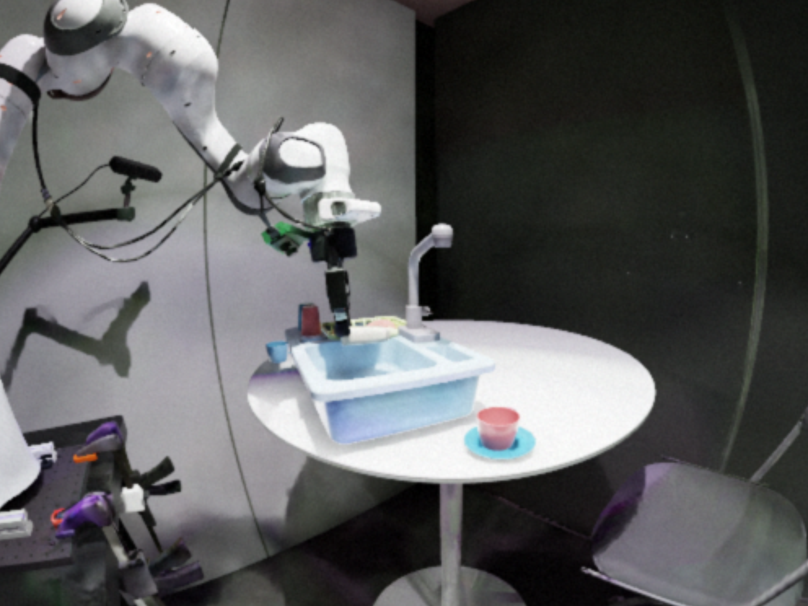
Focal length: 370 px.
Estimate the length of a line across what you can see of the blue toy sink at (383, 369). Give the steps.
Real size: about 25.5 cm
Edges: (295, 363), (468, 376)
Apparent size = sqrt((468 - 295)^2 + (376 - 363)^2) = 173 px
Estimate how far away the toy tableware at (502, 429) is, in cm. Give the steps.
Real size: about 5.1 cm
Edges: (477, 429), (517, 429)
Apparent size = 517 - 477 = 40 px
Depth = focal length * real size / apparent size = 370 * 5.1 / 40 = 47.2 cm
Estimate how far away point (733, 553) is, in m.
0.449
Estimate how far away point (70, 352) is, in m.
0.753
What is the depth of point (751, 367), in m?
0.933
